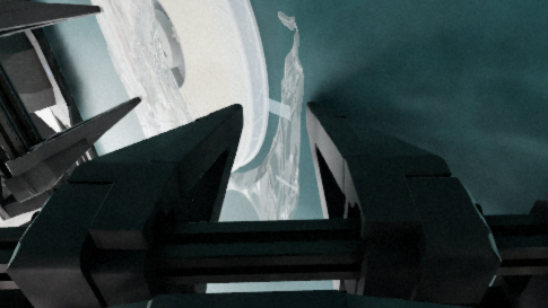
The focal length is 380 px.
> the point at (268, 46) further from lens than the point at (301, 178)
Answer in JSON.
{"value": false}
> How far is the point at (156, 300) from where the picture was taken, in mm? Answer in JSON.
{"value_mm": 53}
> I'd like the distance from the camera to the point at (110, 183). I need it in mm. Answer in JSON.
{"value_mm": 90}
